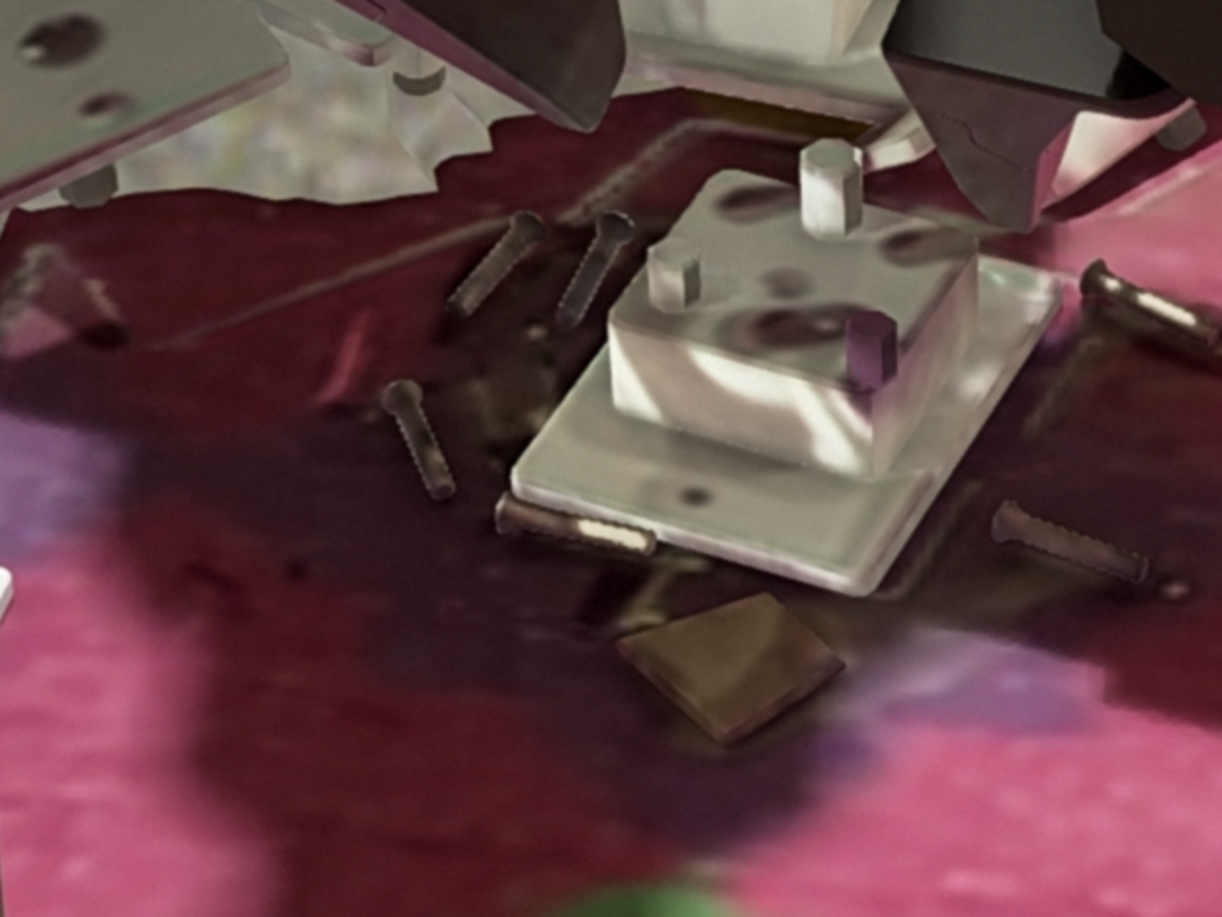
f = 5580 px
the socket at x=759, y=341 width: 40 mm
camera-to-socket at x=759, y=341 distance: 592 mm
